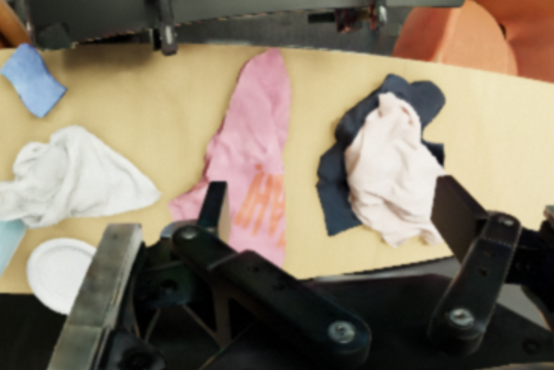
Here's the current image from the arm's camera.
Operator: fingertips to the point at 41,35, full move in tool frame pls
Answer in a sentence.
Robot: Using the gripper's own axes, the move from the fingertips to the point at 41,35 is 28.5 centimetres to the left, 6.1 centimetres up and 25.9 centimetres forward.
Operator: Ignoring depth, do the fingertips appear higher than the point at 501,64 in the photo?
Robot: No.
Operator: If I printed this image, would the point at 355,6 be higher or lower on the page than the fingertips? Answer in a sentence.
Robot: In the image, the point at 355,6 appears higher than the fingertips.
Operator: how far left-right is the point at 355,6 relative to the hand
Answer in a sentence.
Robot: Taken left-right from the claw, the point at 355,6 is located 8.6 centimetres to the right.
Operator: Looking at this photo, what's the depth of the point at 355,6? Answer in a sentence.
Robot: In this image, the depth of the point at 355,6 is roughly 48.1 centimetres.
